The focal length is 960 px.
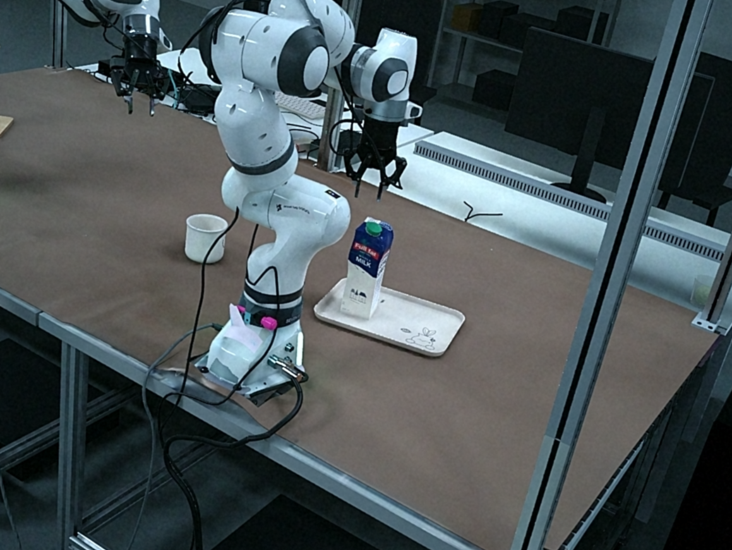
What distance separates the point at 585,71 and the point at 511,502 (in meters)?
1.755

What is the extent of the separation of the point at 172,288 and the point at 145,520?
2.463ft

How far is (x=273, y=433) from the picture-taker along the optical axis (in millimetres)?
1679

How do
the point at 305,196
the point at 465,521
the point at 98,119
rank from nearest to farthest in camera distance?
the point at 465,521, the point at 305,196, the point at 98,119

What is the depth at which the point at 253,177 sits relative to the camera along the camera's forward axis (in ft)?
5.237

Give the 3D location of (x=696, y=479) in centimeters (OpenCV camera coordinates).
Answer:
(75.2, 46.5, 216.6)

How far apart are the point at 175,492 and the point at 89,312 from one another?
847 mm

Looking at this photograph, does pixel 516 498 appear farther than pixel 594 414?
No

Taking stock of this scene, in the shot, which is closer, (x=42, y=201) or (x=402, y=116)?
(x=402, y=116)

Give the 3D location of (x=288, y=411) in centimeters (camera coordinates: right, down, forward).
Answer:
(-14.2, 25.3, 176.5)

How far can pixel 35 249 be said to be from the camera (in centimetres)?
216.6

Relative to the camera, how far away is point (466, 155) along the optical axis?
3325 millimetres

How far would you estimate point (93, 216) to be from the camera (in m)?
2.369

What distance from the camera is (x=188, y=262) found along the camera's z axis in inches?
87.88

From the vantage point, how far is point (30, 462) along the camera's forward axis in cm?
255.2

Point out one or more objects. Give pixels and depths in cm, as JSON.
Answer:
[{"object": "white tray", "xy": [431, 325], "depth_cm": 214.8}]

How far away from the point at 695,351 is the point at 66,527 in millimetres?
1509

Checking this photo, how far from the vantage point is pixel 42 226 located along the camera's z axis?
2273mm
